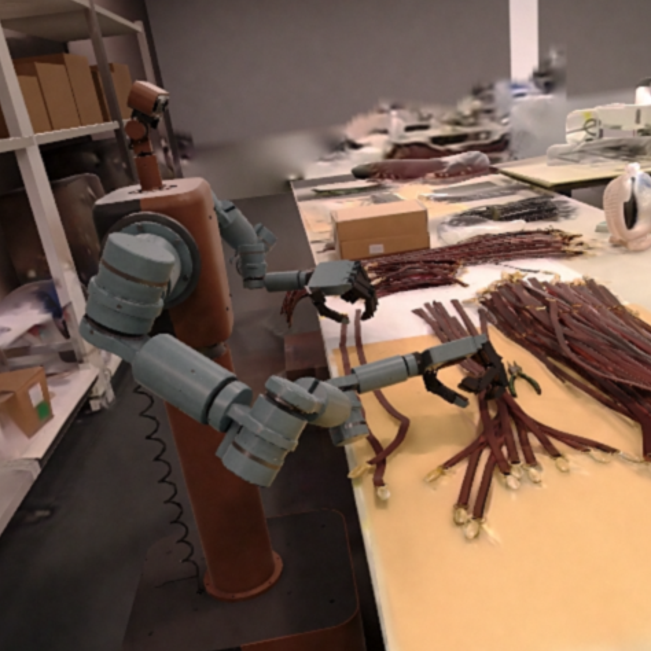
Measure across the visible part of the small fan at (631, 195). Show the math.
Physical span: about 27.2 cm
Edges: (631, 163), (631, 250)
Span in the image = 250 - 163 = 87 px
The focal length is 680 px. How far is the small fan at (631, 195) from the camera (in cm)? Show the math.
Distance = focal length * physical span / span in the image = 680 * 27.2 / 87 = 212.6 cm
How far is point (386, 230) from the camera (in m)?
2.426
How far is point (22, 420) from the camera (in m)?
2.533
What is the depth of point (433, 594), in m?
0.853
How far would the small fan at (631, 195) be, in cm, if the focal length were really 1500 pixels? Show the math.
Distance = focal length * physical span / span in the image = 1500 * 27.2 / 87 = 469.0 cm
